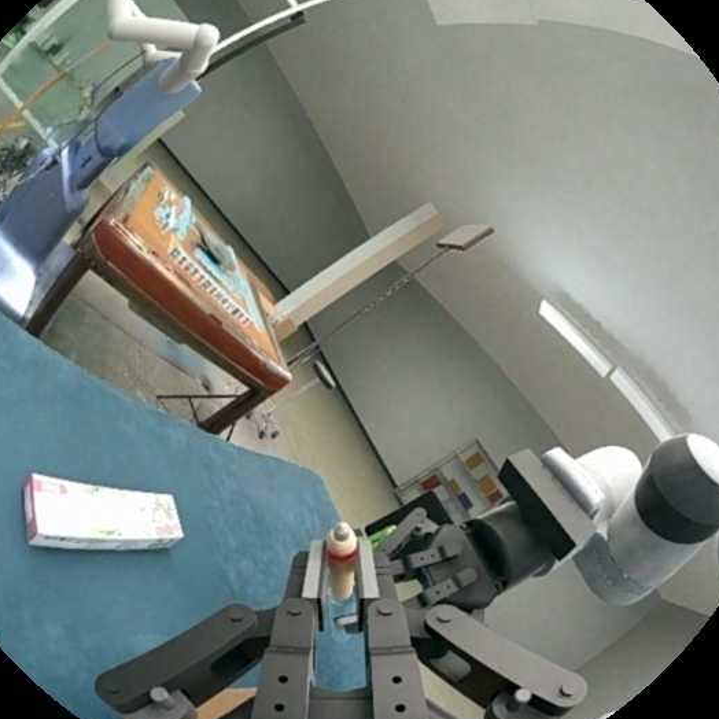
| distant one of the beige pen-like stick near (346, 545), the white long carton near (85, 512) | The white long carton |
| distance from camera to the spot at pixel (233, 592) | 34.8 centimetres |
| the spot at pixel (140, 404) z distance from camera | 42.4 centimetres |
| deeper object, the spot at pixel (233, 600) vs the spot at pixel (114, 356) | The spot at pixel (114, 356) |
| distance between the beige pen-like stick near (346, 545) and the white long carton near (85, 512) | 28.4 centimetres |
